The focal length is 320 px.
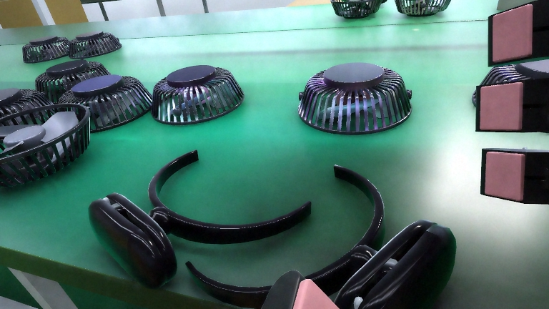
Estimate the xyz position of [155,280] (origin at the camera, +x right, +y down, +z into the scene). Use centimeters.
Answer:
(-7.6, 8.0, 20.6)

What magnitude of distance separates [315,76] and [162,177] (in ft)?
0.77

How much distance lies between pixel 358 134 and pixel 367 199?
110 millimetres

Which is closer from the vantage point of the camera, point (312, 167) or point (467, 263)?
point (467, 263)

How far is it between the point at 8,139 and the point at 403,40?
685 millimetres

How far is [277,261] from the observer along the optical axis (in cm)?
23.5

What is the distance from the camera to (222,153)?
1.223 feet

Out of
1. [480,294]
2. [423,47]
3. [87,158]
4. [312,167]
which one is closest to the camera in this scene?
[480,294]

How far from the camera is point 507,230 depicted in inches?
9.19

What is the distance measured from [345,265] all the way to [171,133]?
31.6 cm

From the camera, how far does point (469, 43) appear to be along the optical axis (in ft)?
1.98

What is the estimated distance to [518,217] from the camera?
0.795 feet

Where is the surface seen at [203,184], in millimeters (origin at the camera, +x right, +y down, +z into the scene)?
(-72, 31, 325)

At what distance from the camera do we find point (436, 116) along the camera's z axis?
387 millimetres

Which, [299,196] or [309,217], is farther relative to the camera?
[299,196]

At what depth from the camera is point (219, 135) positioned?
411 millimetres

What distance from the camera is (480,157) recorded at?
31.0 centimetres

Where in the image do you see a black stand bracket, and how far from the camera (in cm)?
(407, 281), 15.8 cm
